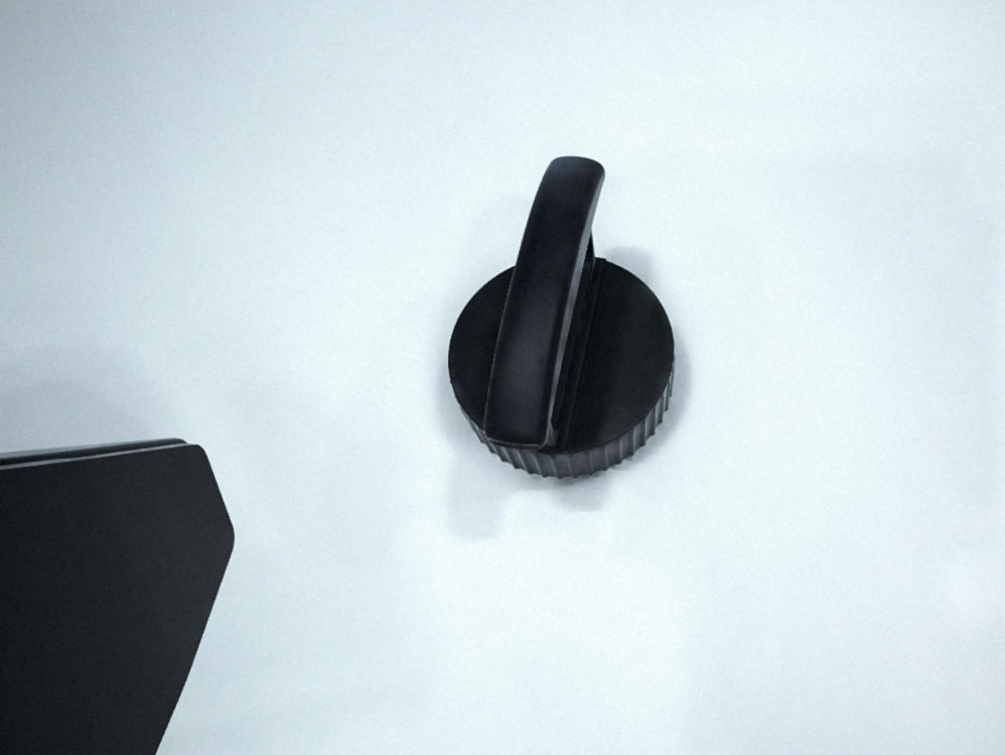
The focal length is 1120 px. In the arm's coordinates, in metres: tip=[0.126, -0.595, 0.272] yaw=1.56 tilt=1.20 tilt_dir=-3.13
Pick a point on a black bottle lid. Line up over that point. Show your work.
Black bottle lid: pixel (581, 355)
Where the gripper would land: below the picture
Error right in the picture: about -0.029 m
Error up in the picture: about 0.126 m
Picture right, in the arm's axes = (cos(yaw), sin(yaw)) = (cos(1.56), sin(1.56)) = (0.011, 1.000)
Picture up, in the arm's axes = (-sin(yaw), cos(yaw)) = (-1.000, 0.011)
Move = error right * picture right + error up * picture up = -0.029 * (0.011, 1.000) + 0.126 * (-1.000, 0.011) = (-0.126, -0.028) m
Target = tip + move = (0.126, -0.595) + (-0.126, -0.028) = (0.000, -0.623) m
Distance to move = sqrt((-0.126)^2 + (-0.028)^2) = 0.129 m
Lined up already (within 0.02 m)? 0.129 >= 0.02, so no
